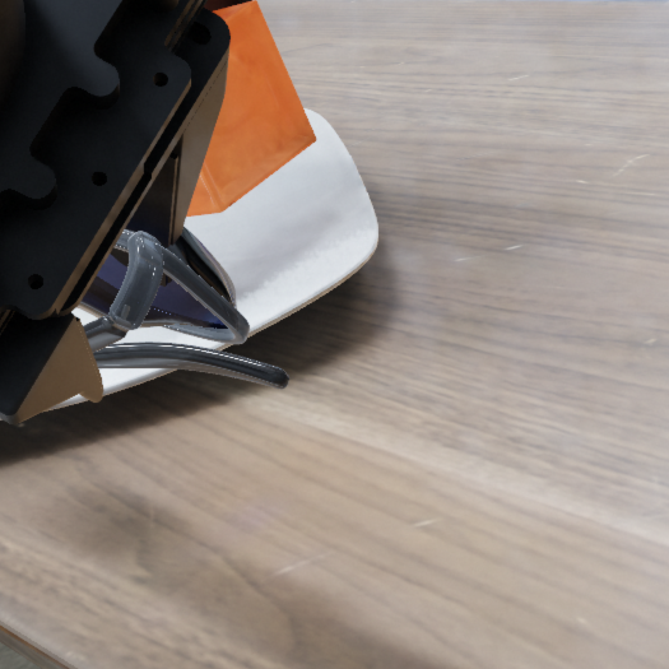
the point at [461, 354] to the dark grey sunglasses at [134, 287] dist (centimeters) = 19
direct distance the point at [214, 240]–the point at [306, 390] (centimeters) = 14
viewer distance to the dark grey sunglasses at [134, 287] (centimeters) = 31
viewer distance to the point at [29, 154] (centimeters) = 25
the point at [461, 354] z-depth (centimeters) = 48
